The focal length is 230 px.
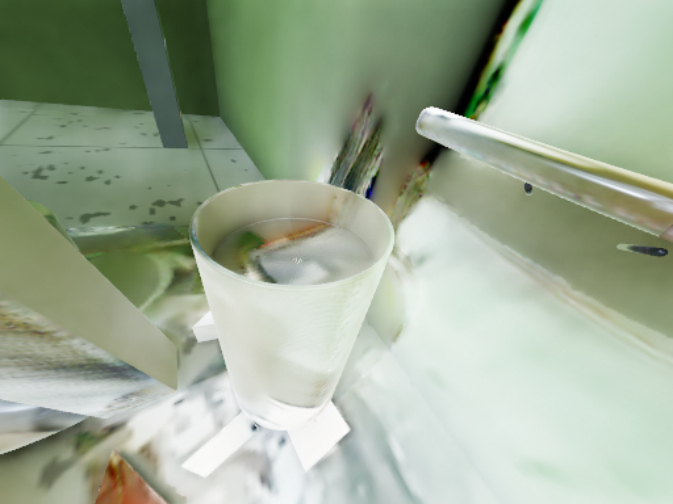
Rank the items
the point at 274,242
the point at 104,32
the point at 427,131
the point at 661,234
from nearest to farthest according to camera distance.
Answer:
1. the point at 661,234
2. the point at 427,131
3. the point at 274,242
4. the point at 104,32

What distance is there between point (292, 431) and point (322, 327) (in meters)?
0.13

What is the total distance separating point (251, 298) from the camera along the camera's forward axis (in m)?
0.07

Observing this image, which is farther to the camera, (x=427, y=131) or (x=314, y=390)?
(x=314, y=390)

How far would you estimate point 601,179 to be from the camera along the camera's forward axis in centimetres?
6.1

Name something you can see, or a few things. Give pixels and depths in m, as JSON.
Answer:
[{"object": "whitish container", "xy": [253, 255], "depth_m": 0.113}, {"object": "white card", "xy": [306, 441], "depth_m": 0.161}, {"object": "white scrap", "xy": [225, 441], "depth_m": 0.153}]

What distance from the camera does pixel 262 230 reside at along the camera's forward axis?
0.13 m

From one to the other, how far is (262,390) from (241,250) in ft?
0.25

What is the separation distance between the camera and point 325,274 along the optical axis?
0.11 m

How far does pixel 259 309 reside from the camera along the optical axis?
0.247ft

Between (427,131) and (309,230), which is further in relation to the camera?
(309,230)

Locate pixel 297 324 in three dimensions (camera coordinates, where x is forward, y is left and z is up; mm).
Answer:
(81, 14, -26)

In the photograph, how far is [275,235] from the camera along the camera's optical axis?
0.419ft

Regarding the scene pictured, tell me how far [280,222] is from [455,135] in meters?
0.10

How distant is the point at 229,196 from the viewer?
11.0cm

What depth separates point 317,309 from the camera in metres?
0.08

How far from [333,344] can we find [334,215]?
0.08 metres

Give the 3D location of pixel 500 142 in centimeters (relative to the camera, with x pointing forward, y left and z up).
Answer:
(7.8, -5.6, 3.8)
